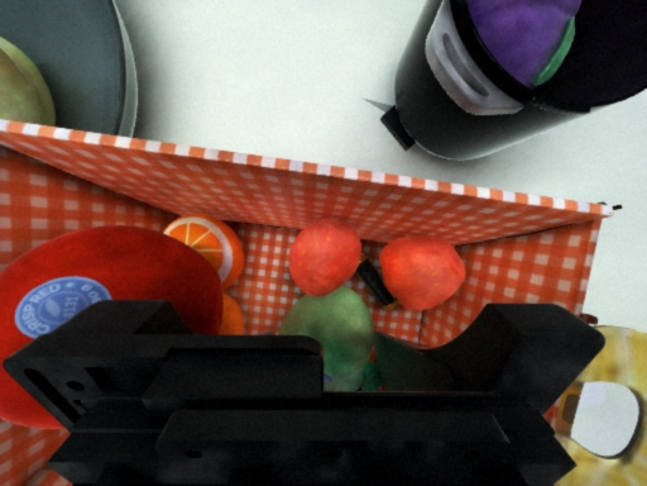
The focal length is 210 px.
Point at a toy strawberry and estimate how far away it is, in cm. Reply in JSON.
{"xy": [416, 277], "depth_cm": 13.0}
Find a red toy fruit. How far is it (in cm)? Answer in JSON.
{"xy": [329, 242], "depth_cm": 12.1}
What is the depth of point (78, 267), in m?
0.07
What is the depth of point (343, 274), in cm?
13.1
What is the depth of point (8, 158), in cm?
9.0
